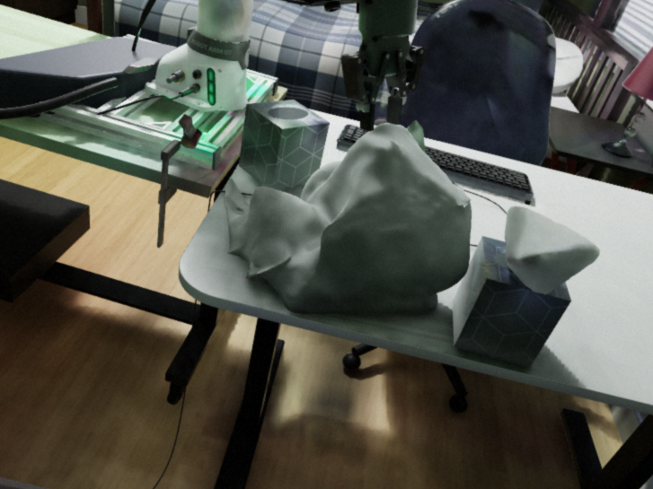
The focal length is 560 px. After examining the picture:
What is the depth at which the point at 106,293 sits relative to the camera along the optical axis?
160.4 centimetres

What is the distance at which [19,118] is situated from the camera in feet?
3.559

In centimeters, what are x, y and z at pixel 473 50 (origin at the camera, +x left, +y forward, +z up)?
(-42.3, 163.5, 55.6)

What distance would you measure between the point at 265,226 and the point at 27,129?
0.552m

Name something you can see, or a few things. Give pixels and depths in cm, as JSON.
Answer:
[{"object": "tissue", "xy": [535, 234], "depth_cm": 71.3}, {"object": "black keyboard", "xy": [464, 172], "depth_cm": 127.0}, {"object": "red lamp", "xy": [648, 82], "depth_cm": 169.4}, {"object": "crumpled towel", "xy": [364, 251], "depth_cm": 77.5}]

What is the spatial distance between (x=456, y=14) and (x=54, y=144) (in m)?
1.144

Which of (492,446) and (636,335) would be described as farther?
(492,446)

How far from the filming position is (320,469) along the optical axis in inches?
55.05

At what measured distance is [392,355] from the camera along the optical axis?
180.0cm

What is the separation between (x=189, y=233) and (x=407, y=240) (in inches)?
58.29

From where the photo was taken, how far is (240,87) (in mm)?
1234

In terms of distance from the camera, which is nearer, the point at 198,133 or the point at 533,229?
the point at 533,229

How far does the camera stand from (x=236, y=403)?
151.6cm

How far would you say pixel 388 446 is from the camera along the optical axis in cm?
150.2

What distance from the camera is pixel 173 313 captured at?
63.05 inches

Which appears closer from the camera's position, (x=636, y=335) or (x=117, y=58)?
(x=636, y=335)

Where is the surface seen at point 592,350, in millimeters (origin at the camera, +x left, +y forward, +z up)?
(-412, 862, -165)

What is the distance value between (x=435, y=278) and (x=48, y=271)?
1.272m
